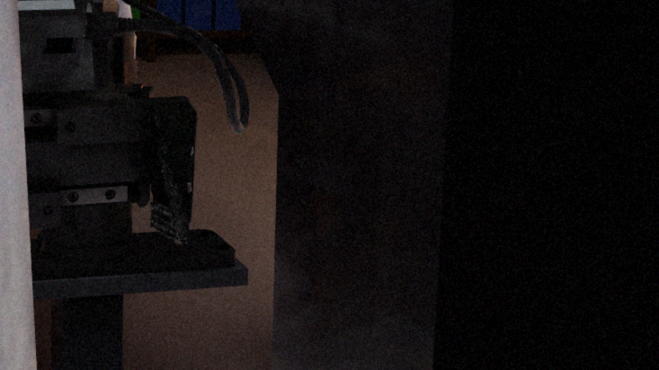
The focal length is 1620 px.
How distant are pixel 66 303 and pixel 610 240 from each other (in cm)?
63.9

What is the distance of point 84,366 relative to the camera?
1115 mm

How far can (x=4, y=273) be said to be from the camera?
0.600 metres

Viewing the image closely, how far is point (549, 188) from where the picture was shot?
0.512 m

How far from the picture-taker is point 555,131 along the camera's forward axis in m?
0.509

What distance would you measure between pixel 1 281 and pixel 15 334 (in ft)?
0.076

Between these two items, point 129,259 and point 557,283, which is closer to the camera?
point 557,283

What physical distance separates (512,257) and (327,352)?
113 millimetres

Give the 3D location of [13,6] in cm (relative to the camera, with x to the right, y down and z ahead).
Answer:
(-11.6, -6.6, 59.0)

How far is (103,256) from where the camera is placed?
1.087 metres

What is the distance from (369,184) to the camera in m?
0.557

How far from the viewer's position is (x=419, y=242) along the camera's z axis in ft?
1.704

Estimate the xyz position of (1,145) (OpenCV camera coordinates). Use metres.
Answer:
(-0.120, -0.015, 0.589)

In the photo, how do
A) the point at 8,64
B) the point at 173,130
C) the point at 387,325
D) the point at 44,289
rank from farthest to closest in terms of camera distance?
the point at 44,289, the point at 173,130, the point at 8,64, the point at 387,325

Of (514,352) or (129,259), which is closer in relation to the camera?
(514,352)

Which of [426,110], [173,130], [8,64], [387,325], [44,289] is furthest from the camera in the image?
[44,289]

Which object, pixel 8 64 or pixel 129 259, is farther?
pixel 129 259

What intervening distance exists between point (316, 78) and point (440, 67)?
0.110 meters

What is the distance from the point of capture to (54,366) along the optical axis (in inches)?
44.82

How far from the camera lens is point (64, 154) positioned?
0.829 metres

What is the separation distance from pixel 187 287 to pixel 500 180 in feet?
2.051

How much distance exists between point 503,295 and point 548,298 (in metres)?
0.016

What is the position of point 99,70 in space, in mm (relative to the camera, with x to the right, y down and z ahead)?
(-135, -67, 946)
